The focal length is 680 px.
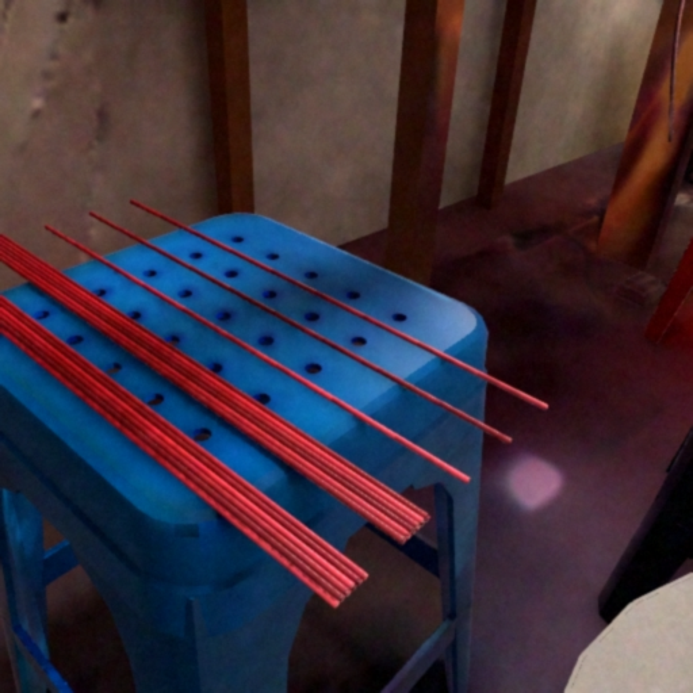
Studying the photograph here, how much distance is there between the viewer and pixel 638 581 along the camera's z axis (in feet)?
2.468

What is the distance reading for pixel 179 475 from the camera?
0.328 metres

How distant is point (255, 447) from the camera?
1.154ft

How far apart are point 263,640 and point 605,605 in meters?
0.571

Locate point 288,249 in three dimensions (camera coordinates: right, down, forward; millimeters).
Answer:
(-46, -77, 543)

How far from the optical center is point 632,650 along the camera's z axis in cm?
47.5

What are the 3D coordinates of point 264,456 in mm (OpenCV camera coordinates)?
(-42, 56, 346)

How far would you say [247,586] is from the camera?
0.339m

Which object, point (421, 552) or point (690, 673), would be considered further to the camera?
point (421, 552)

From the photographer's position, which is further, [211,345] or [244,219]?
[244,219]

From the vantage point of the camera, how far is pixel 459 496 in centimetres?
50.8

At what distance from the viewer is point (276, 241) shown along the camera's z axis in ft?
1.818

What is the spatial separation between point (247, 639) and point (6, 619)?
1.080 feet

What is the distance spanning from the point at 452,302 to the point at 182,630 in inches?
10.80

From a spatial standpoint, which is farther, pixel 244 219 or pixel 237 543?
pixel 244 219

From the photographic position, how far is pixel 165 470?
33.5 centimetres

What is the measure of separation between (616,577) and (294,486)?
0.591 meters
